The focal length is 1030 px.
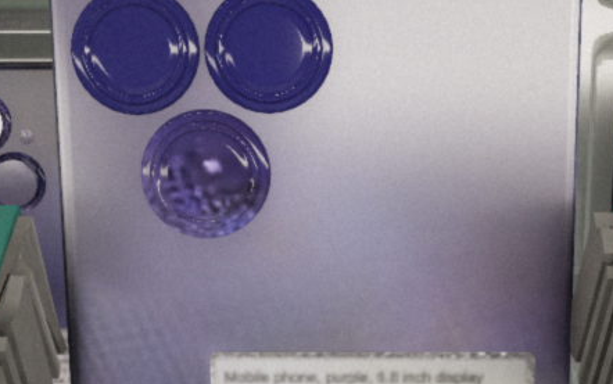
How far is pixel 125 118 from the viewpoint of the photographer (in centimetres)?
15.4

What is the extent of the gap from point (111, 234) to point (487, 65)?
62 mm

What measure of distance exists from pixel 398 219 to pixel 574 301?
0.030 m

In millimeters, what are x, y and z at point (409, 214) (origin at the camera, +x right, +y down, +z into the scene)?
(16, 3, 155)

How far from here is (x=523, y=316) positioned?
15.8 cm

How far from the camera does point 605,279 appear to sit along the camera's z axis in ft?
0.456

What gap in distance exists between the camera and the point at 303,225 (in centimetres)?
15.6

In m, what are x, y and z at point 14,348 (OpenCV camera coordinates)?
(-0.038, 0.020, 0.134)

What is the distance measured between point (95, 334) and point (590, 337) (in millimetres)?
74

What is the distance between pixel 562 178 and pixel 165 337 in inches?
2.57

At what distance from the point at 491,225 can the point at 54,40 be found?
71 millimetres

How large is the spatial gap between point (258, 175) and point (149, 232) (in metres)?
0.019

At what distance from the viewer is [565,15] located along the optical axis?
15.1cm

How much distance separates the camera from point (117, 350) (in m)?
0.159

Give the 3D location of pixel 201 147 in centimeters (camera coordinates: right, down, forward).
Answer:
(-1.6, -0.7, 15.3)

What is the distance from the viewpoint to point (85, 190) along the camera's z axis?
0.155m

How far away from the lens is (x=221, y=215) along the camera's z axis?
155 millimetres

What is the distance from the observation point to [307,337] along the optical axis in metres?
0.159
